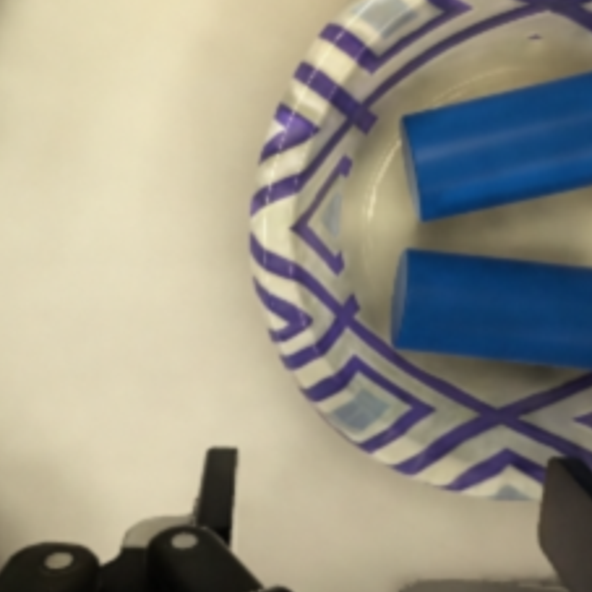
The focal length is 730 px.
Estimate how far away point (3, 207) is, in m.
0.231
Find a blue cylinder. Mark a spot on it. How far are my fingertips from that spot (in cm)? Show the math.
Where the fingertips would meet: at (383, 475), depth ≈ 16.8 cm
Blue cylinder: at (491, 324), depth ≈ 19.8 cm
Forward = object depth - fingertip depth = 19.8 - 16.8 = 3.0 cm
Right of the fingertips ≈ 3.4 cm
Down from the fingertips ≈ -3.5 cm
Distance = √(forward² + right² + down²) = √(3.0² + 3.4² + (-3.5)²) = 5.7 cm
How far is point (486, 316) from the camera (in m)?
0.197
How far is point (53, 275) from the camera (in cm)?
23.6
